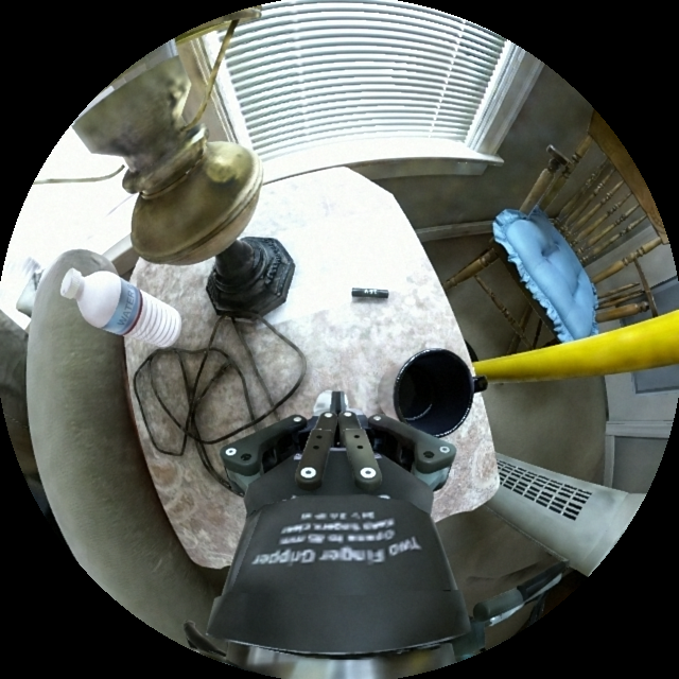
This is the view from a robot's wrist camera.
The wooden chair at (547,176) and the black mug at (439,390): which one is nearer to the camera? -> the black mug
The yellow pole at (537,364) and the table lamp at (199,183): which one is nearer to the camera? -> the table lamp
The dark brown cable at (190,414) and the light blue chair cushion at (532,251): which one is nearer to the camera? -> the dark brown cable
